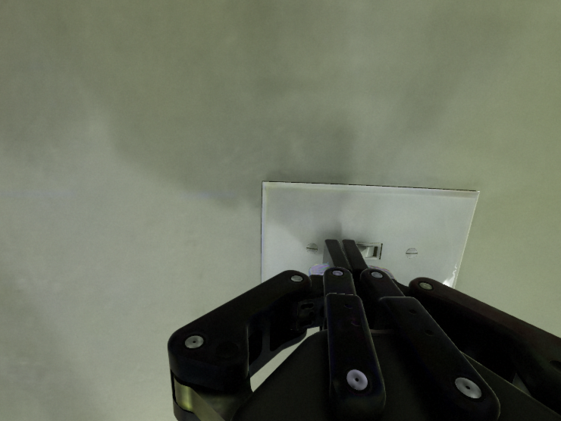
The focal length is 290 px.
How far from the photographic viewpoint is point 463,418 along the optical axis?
6.1cm

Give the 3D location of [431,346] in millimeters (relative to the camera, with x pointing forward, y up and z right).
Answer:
(78, -37, 41)

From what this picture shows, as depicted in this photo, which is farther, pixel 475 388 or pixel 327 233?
pixel 327 233

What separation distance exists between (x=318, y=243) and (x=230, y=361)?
110 millimetres

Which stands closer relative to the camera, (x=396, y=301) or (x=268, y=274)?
(x=396, y=301)

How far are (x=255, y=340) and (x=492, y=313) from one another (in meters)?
0.08

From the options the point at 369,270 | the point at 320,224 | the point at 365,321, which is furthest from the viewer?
the point at 320,224

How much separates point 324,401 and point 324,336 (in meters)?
0.02

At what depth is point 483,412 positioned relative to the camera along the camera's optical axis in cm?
6.1

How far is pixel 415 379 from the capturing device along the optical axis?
0.248 ft

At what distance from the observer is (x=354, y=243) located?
6.28 inches

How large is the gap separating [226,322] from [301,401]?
0.105ft

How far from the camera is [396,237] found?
174 millimetres

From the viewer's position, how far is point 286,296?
0.351ft

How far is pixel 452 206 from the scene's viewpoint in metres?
0.16

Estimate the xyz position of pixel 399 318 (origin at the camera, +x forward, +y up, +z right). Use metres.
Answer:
(0.089, -0.034, 0.037)

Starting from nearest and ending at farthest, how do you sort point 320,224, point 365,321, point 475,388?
point 475,388
point 365,321
point 320,224

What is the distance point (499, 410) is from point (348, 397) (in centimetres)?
3.3

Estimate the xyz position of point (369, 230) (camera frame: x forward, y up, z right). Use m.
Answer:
(0.173, -0.013, 0.054)

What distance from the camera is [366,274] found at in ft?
0.40

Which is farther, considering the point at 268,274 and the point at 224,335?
the point at 268,274

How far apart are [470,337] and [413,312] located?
1.11 inches

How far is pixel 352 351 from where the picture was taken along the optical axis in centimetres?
7.3
